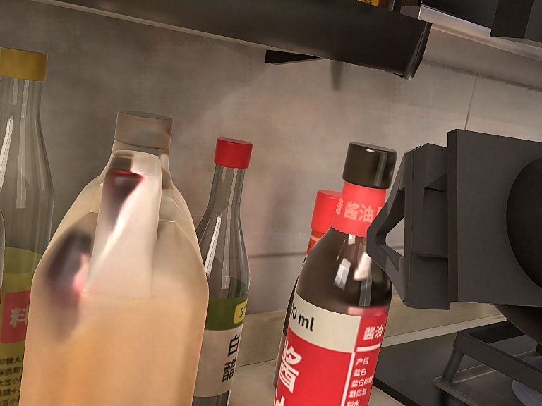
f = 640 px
The burner pan support @ (497, 361) to the surface at (145, 94), how far, in centimeters?
=> Roughly 40.3cm in a straight line.
Camera-to-translucent plastic jug @ (92, 306) range, in centimeters?
=> Close to 33.0cm.
From the camera, how far is the burner pan support @ (497, 361), in centimeters?
=> Somewhere near 60.2cm.
Can you tell how far the surface at (386, 170) is from the camera, in centimeters?
=> I'd say 40.0cm.
distance from camera to the surface at (209, 380), in centimeters?
=> It's about 51.4cm away.
Distance from camera: which is greater, the surface at (508, 383) or the surface at (521, 271)?
=> The surface at (508, 383) is deeper.
Depth-wise, which is further back, the surface at (212, 64) or the surface at (394, 214)?
=> The surface at (212, 64) is further.
Has the surface at (145, 94) got more than 30cm of space between it and the camera?
=> yes
